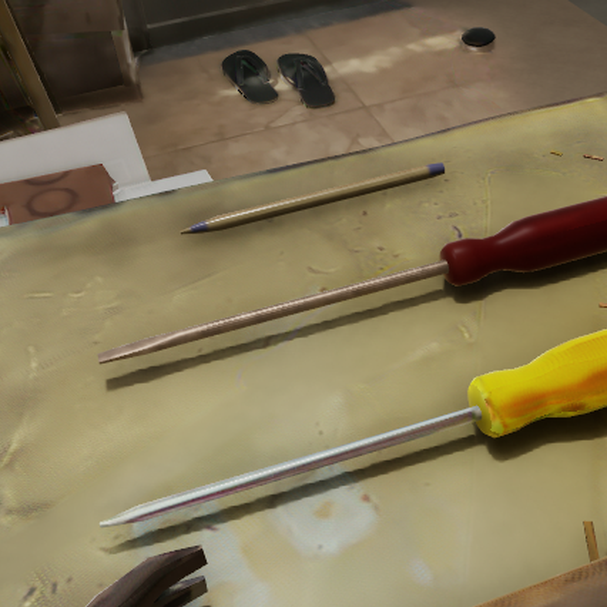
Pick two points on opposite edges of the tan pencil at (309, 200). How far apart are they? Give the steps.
Real size ~ 13.8 cm
Edges: (180, 232), (444, 167)
Size in the image = sqrt((444 - 180)**2 + (232 - 167)**2) = 272 px
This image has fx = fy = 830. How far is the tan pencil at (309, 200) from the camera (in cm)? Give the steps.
Distance = focal length * real size / size in the image = 830 * 13.8 / 272 = 42.1 cm
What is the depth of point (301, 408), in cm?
32.4
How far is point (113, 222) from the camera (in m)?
0.414
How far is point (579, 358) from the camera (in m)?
0.304
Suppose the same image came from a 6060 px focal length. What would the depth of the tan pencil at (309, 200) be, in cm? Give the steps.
Distance = focal length * real size / size in the image = 6060 * 13.8 / 272 = 307.5 cm
